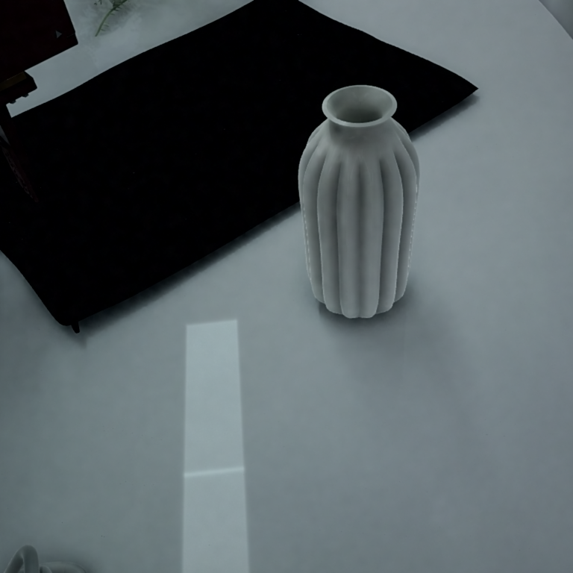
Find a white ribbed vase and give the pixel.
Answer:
(374, 260)

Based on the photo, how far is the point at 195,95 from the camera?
0.56 meters

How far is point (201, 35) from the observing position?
628 millimetres

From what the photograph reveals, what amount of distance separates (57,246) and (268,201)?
14.1 centimetres

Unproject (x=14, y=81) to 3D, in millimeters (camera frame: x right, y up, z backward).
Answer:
(-149, 112, -385)

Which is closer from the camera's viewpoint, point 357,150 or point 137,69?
point 357,150

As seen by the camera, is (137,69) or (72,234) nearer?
(72,234)

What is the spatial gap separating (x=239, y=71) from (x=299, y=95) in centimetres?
6.5

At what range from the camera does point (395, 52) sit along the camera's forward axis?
22.80 inches

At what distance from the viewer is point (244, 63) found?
58.9 centimetres

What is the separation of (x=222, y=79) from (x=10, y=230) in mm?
214

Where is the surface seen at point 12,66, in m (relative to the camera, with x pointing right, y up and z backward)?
(-0.147, 0.118, -0.375)

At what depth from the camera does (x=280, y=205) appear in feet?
1.52

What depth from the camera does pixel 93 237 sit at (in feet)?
1.51

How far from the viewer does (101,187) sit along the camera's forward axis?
1.609 feet

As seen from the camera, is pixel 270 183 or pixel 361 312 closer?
pixel 361 312

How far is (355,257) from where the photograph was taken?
1.171ft

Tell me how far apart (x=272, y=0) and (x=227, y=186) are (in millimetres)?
269
